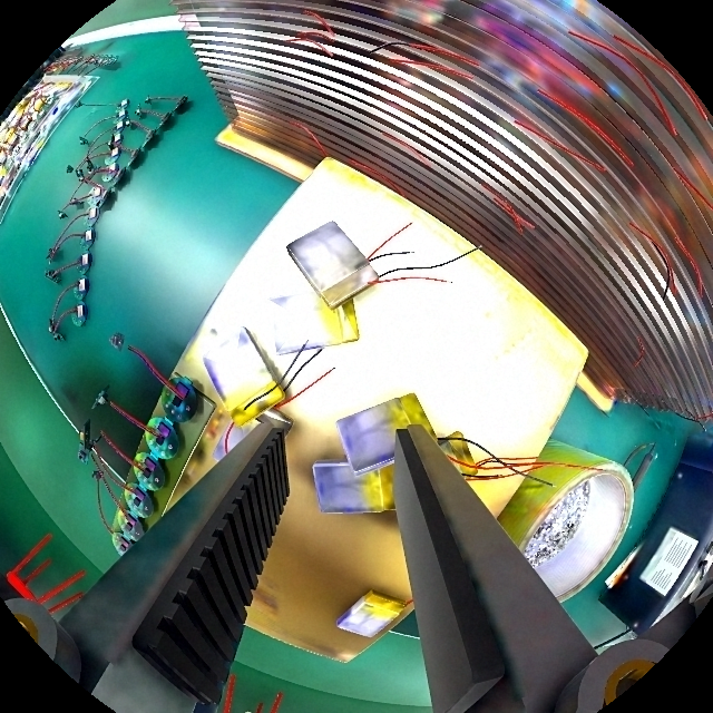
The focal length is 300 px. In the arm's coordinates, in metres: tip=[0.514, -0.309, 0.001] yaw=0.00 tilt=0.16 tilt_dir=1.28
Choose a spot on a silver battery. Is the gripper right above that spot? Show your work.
Silver battery: pixel (345, 270)
Going straight down, the gripper lands at: (340, 438)
Offset right in the image ≈ 0.001 m
Offset up in the image ≈ 0.057 m
Image right, in the arm's axes = (cos(yaw), sin(yaw)) = (cos(0.00), sin(0.00)) = (1.000, 0.000)
Image up, in the arm's axes = (-sin(yaw), cos(yaw)) = (0.000, 1.000)
Move = offset right × image right + offset up × image up = 0.001 × (1.000, 0.000) + 0.057 × (0.000, 1.000) = (0.001, 0.057) m
Goal = tip + move = (0.514, -0.309) + (0.001, 0.057) = (0.515, -0.252) m
Length of the move = √(0.001² + 0.057²) = 0.057 m
Lined up (within 0.02 m)? 0.057 ≥ 0.02, so no
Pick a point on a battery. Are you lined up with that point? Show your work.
Battery: pixel (374, 618)
Going straight down, the gripper lands at: (340, 438)
Offset right in the image ≈ 0.014 m
Offset up in the image ≈ -0.089 m
Image right, in the arm's axes = (cos(yaw), sin(yaw)) = (cos(0.00), sin(0.00)) = (1.000, 0.000)
Image up, in the arm's axes = (-sin(yaw), cos(yaw)) = (0.000, 1.000)
Move = offset right × image right + offset up × image up = 0.014 × (1.000, 0.000) + (-0.089) × (0.000, 1.000) = (0.014, -0.089) m
Goal = tip + move = (0.514, -0.309) + (0.014, -0.089) = (0.528, -0.398) m
Length of the move = √(0.014² + (-0.089)²) = 0.090 m
Lined up (within 0.02 m)? 0.090 ≥ 0.02, so no
